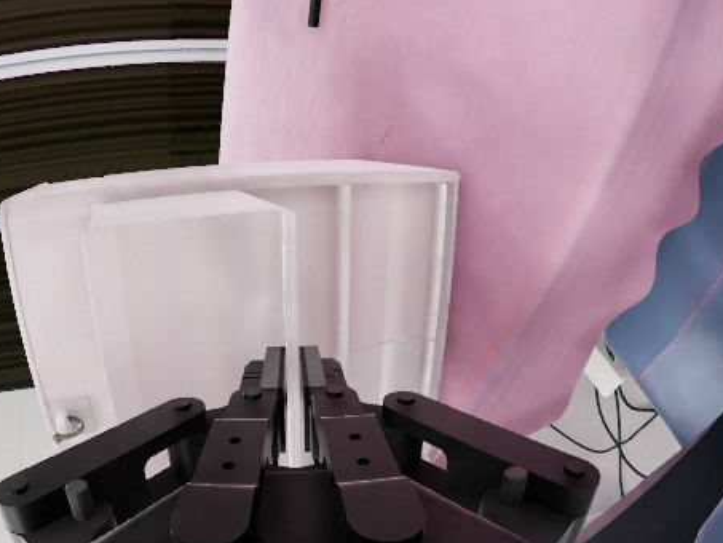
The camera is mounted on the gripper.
[INFO] the point at <205, 217> z-depth: 139 millimetres
[INFO] the point at <316, 328> camera depth: 259 millimetres
[INFO] the point at <337, 190> depth value: 243 millimetres
[INFO] the point at <173, 521> distance from lens: 56 millimetres
